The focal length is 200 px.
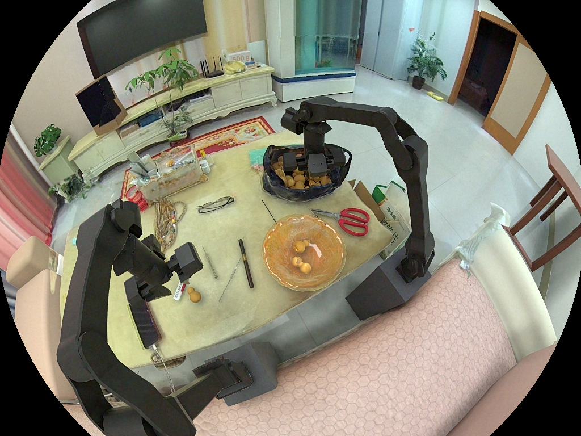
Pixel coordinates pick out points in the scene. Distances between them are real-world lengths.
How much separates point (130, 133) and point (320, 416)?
2.421 m

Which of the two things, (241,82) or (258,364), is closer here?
(258,364)

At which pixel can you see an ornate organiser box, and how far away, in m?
[162,186], 0.668 m

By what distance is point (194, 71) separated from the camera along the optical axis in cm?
137.7

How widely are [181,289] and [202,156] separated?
0.528m

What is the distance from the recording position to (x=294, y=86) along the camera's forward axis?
2.010 meters

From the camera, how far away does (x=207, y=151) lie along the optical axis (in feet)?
5.290

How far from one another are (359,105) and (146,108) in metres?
1.975

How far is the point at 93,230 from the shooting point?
16.5cm

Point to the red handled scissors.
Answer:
[346,222]

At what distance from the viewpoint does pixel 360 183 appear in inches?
40.66

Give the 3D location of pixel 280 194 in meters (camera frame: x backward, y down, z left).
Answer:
(-0.658, -0.077, 0.032)

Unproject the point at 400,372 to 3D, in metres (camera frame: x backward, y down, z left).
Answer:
(-0.403, 0.440, -0.313)

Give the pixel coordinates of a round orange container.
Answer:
[332, 259]

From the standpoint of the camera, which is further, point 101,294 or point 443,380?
point 443,380

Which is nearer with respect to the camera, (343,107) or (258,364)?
(343,107)

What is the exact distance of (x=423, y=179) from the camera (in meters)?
0.343

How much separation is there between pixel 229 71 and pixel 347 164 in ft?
5.692

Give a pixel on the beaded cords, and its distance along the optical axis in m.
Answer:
[158,209], 0.674 m

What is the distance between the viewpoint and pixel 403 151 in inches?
12.11

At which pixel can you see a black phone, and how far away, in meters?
(146,332), 0.417 meters

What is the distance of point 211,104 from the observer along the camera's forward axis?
1.721m
